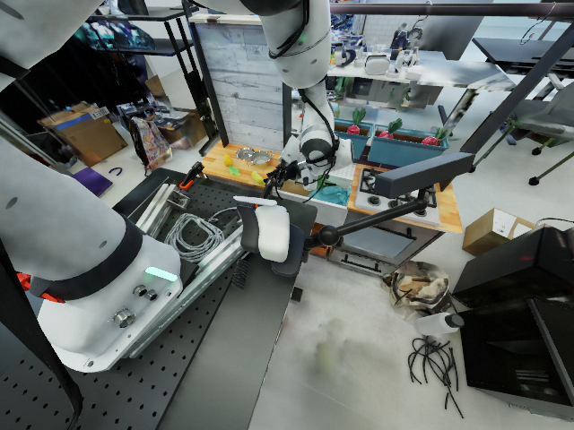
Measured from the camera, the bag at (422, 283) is 97 cm away.
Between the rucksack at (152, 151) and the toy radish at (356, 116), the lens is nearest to the toy radish.
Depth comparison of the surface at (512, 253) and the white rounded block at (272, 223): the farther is the surface at (512, 253).
